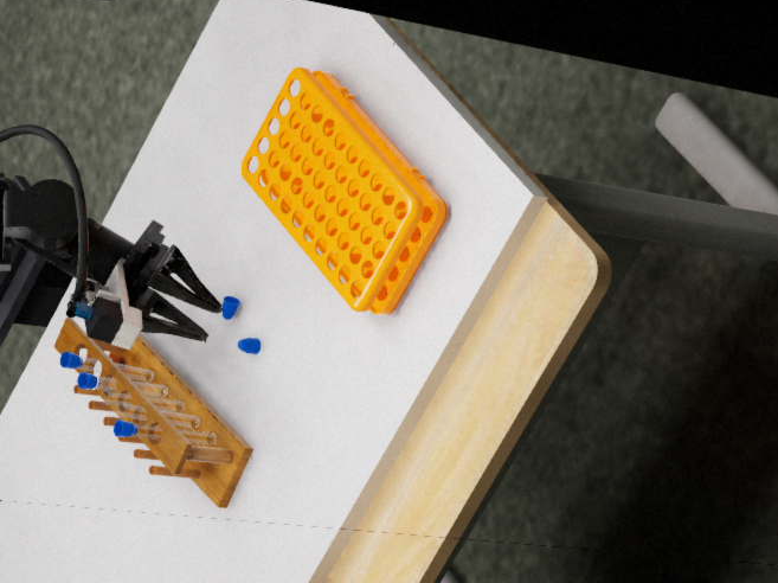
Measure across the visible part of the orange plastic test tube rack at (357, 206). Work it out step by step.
Real size ≈ 13.6 cm
Edges: (291, 236), (394, 144)
Size in the image = √((394 - 291)² + (236 - 144)²) = 138 px
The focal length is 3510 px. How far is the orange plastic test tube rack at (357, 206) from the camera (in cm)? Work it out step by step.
Distance from the camera = focal length · real size / size in the image = 3510 · 13.6 / 138 = 345.9 cm
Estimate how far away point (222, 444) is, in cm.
338.6
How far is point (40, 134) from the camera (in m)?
3.258
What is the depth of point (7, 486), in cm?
365.4
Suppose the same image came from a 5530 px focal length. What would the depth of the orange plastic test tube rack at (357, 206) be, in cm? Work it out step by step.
Distance from the camera = focal length · real size / size in the image = 5530 · 13.6 / 138 = 545.0 cm
